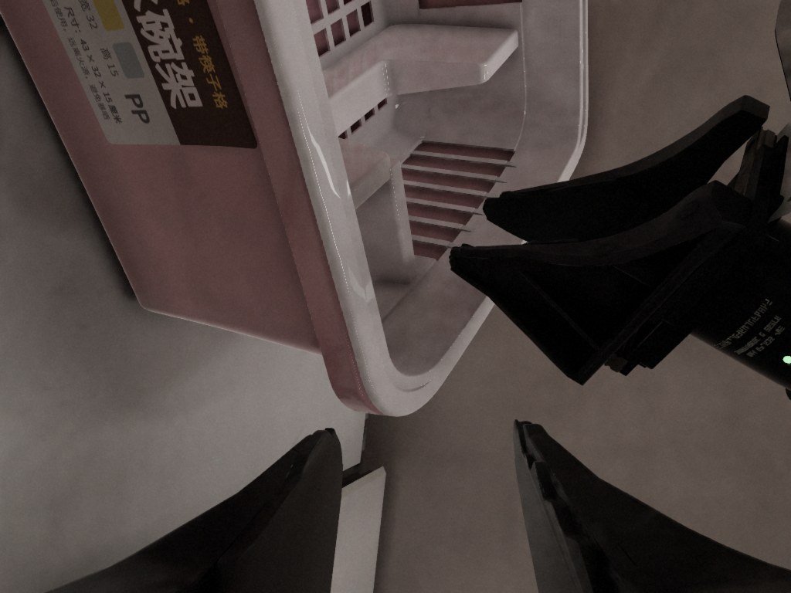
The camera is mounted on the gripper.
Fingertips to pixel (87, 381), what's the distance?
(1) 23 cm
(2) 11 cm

1

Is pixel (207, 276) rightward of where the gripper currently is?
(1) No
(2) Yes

1

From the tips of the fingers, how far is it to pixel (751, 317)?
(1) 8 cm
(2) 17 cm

2

